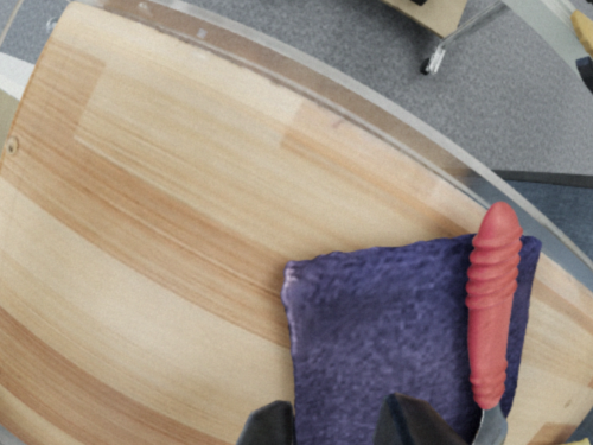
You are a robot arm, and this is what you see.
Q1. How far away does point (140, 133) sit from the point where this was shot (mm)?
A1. That's 95mm.

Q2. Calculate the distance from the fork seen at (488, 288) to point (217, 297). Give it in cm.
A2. The distance is about 8.9cm.

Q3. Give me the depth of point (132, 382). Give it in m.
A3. Looks like 0.111m.

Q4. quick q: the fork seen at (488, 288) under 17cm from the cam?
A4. yes

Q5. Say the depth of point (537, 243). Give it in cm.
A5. Roughly 10.2cm.

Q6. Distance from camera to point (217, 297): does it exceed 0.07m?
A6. yes

